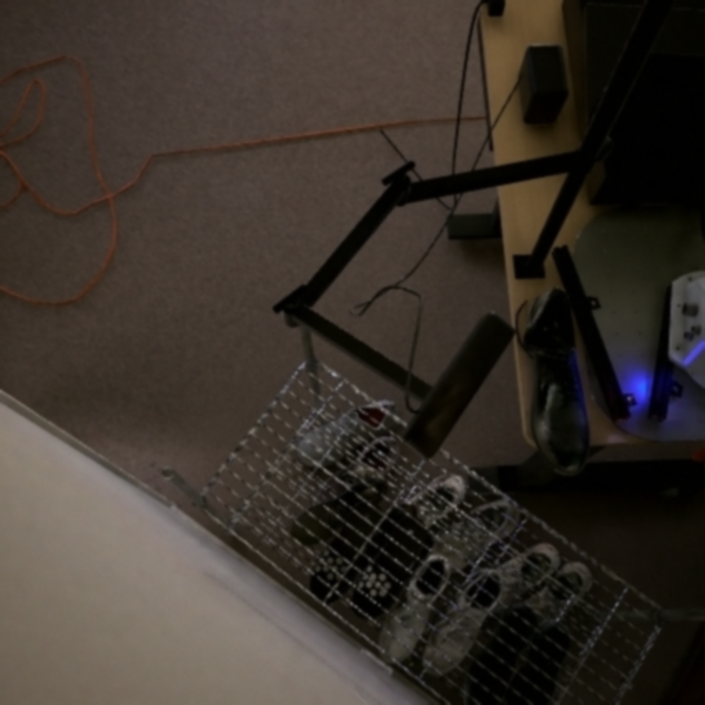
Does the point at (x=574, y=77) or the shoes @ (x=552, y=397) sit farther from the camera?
The point at (x=574, y=77).
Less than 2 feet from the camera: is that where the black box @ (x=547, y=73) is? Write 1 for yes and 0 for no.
0
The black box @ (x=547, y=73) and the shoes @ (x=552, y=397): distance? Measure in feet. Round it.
2 feet.
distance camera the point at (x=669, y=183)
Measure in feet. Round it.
5 feet.
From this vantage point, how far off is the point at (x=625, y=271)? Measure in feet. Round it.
5 feet.
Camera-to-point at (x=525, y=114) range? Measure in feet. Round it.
5 feet.
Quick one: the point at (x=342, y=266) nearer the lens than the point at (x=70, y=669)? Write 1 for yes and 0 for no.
0
